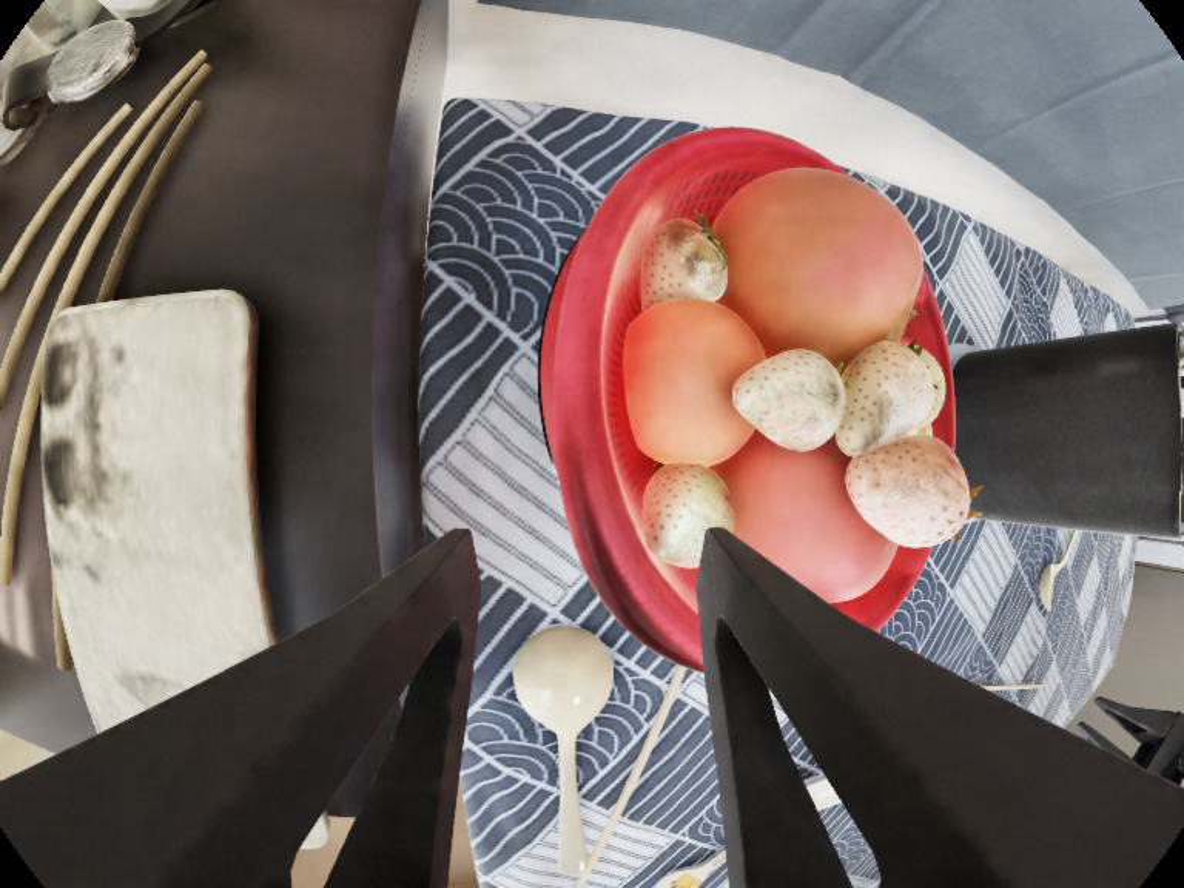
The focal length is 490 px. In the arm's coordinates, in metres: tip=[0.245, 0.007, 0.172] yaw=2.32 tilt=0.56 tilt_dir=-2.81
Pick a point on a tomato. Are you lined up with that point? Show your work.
Tomato: pixel (699, 413)
Spot straight below the gripper: (520, 491)
Gap right in the image ≈ 0.037 m
Gap up in the image ≈ 0.027 m
Image right, in the arm's axes = (cos(yaw), sin(yaw)) = (cos(2.32), sin(2.32)) = (-0.681, 0.732)
Image up, in the arm's axes = (-sin(yaw), cos(yaw)) = (-0.732, -0.681)
Move = gap right · image right + gap up · image up = 0.037 · (-0.681, 0.732) + 0.027 · (-0.732, -0.681) = (-0.045, 0.009) m
Goal = tip + move = (0.245, 0.007) + (-0.045, 0.009) = (0.200, 0.016) m
Length of the move = √((-0.045)² + 0.009²) = 0.046 m
Lined up (within 0.02 m)? 0.046 ≥ 0.02, so no
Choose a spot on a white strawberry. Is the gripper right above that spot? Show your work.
White strawberry: pixel (671, 269)
Spot straight below the gripper: (520, 491)
Gap right in the image ≈ 0.035 m
Gap up in the image ≈ 0.068 m
Image right, in the arm's axes = (cos(yaw), sin(yaw)) = (cos(2.32), sin(2.32)) = (-0.681, 0.732)
Image up, in the arm's axes = (-sin(yaw), cos(yaw)) = (-0.732, -0.681)
Move = gap right · image right + gap up · image up = 0.035 · (-0.681, 0.732) + 0.068 · (-0.732, -0.681) = (-0.074, -0.021) m
Goal = tip + move = (0.245, 0.007) + (-0.074, -0.021) = (0.171, -0.014) m
Length of the move = √((-0.074)² + (-0.021)²) = 0.077 m
Lined up (within 0.02 m)? 0.077 ≥ 0.02, so no
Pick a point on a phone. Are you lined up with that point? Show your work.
Phone: pixel (176, 504)
Spot straight below the gripper: (520, 491)
Gap right in the image ≈ -0.098 m
Gap up in the image ≈ 0.004 m
Image right, in the arm's axes = (cos(yaw), sin(yaw)) = (cos(2.32), sin(2.32)) = (-0.681, 0.732)
Image up, in the arm's axes = (-sin(yaw), cos(yaw)) = (-0.732, -0.681)
Move = gap right · image right + gap up · image up = -0.098 · (-0.681, 0.732) + 0.004 · (-0.732, -0.681) = (0.064, -0.074) m
Goal = tip + move = (0.245, 0.007) + (0.064, -0.074) = (0.309, -0.067) m
Length of the move = √(0.064² + (-0.074)²) = 0.098 m
Lined up (within 0.02 m)? 0.098 ≥ 0.02, so no
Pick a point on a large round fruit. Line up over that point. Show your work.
Large round fruit: pixel (807, 273)
Spot straight below the gripper: (520, 491)
Gap right in the image ≈ 0.063 m
Gap up in the image ≈ 0.064 m
Image right, in the arm's axes = (cos(yaw), sin(yaw)) = (cos(2.32), sin(2.32)) = (-0.681, 0.732)
Image up, in the arm's axes = (-sin(yaw), cos(yaw)) = (-0.732, -0.681)
Move = gap right · image right + gap up · image up = 0.063 · (-0.681, 0.732) + 0.064 · (-0.732, -0.681) = (-0.090, 0.003) m
Goal = tip + move = (0.245, 0.007) + (-0.090, 0.003) = (0.155, 0.010) m
Length of the move = √((-0.090)² + 0.003²) = 0.090 m
Lined up before moving (within 0.02 m)? 0.090 ≥ 0.02, so no
